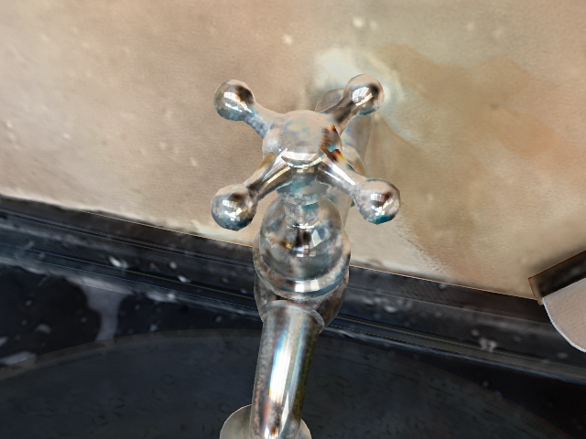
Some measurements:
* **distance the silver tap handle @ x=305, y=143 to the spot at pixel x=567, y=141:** 13 cm
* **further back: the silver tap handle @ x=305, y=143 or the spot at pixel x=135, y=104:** The spot at pixel x=135, y=104
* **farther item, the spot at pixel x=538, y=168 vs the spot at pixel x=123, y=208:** The spot at pixel x=123, y=208
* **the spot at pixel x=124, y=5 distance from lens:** 22 cm
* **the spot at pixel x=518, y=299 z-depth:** 30 cm
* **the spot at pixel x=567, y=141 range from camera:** 23 cm
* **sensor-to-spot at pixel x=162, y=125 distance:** 26 cm
